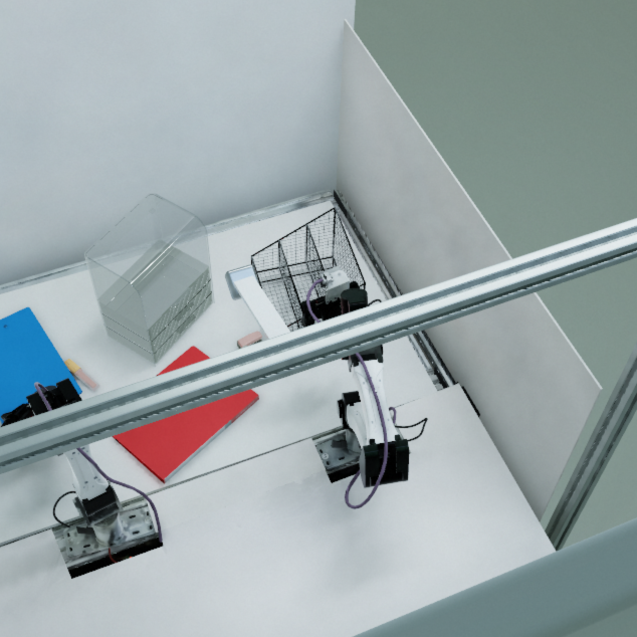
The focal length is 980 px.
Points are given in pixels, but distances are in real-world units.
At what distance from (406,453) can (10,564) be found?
0.913m

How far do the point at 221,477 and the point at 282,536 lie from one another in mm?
205

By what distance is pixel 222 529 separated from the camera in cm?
221.3

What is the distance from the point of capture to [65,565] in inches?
84.93

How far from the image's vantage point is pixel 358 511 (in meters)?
2.246

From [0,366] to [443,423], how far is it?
3.611 feet

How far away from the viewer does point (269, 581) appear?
214.4cm

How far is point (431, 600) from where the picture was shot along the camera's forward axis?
2126 mm

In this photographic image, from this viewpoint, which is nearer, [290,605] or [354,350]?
[354,350]

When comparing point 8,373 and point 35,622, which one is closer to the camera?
point 35,622

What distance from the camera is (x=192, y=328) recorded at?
2548 millimetres

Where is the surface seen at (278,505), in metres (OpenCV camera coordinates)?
(-0.091, 0.429, 2.251)

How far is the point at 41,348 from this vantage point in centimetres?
246.6

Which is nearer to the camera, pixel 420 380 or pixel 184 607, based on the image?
pixel 184 607

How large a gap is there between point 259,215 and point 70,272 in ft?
1.812

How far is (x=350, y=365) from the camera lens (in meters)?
2.049

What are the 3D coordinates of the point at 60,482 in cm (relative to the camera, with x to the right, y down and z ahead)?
(-59.7, 38.1, 227.9)
